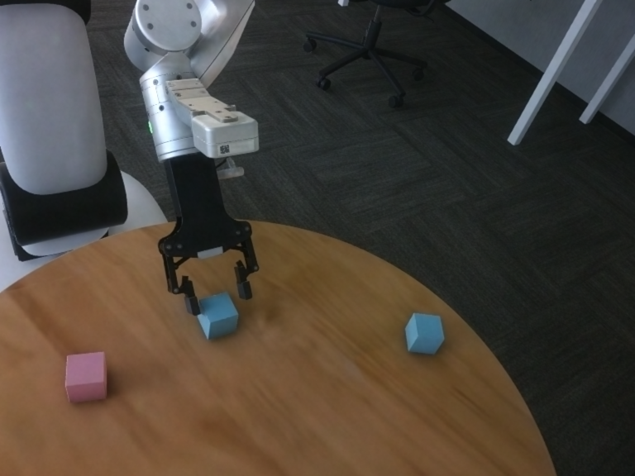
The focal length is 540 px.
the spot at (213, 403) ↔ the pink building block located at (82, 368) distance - 12 centimetres.
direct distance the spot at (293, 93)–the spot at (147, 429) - 206 centimetres.
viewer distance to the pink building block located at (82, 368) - 46 centimetres.
